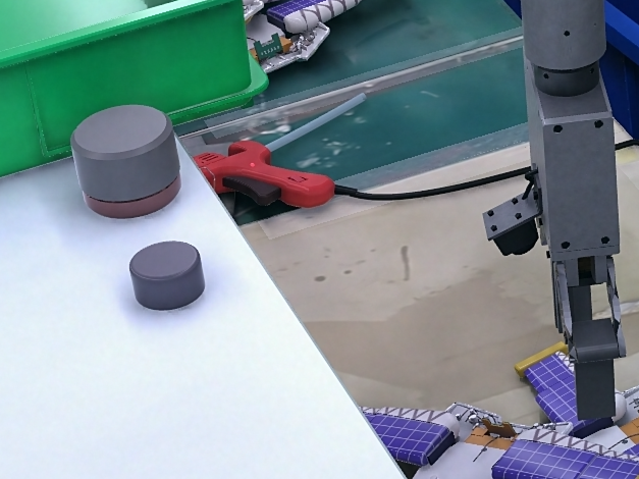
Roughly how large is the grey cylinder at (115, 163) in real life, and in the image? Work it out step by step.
Physical size ~ 5.9 cm
Edges: (76, 171), (177, 151)
Apparent size = sqrt((177 - 76)**2 + (171 - 151)**2) = 103 px
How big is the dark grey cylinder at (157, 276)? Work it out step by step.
Physical size ~ 3.9 cm
Edges: (132, 282), (202, 268)
Apparent size = sqrt((202 - 132)**2 + (282 - 268)**2) = 71 px
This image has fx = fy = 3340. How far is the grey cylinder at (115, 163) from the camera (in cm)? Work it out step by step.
Distance from the camera = focal length * physical size / apparent size = 3340 * 5.9 / 103 = 191.3 cm
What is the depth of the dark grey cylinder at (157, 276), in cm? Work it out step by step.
Distance from the camera = focal length * physical size / apparent size = 3340 * 3.9 / 71 = 183.5 cm
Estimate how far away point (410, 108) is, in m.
2.740
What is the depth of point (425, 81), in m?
2.775
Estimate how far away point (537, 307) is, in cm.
246.8
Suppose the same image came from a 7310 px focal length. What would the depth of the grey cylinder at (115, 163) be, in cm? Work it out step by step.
Distance from the camera = focal length * physical size / apparent size = 7310 * 5.9 / 103 = 418.7 cm
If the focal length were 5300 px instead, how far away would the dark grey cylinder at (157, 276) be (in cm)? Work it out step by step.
Distance from the camera = focal length * physical size / apparent size = 5300 * 3.9 / 71 = 291.1 cm
